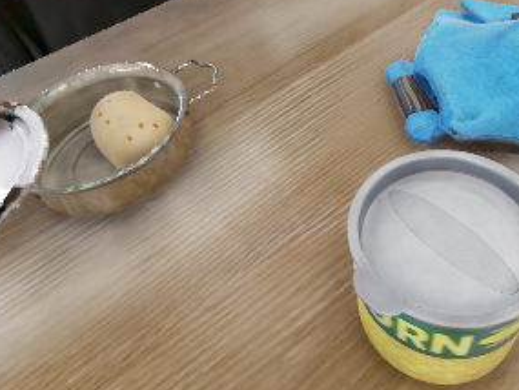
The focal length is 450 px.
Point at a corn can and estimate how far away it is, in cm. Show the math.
Position in the image: (447, 367)
Edges: (368, 337), (509, 349)
Size in pixels = sqrt((509 - 368)^2 + (349 - 337)^2) = 142 px
Physical size: about 5.0 cm
Depth = focal length * physical size / size in pixels = 450 * 5.0 / 142 = 15.8 cm
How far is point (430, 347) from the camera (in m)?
0.139
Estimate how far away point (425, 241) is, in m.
0.149
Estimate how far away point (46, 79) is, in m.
0.323
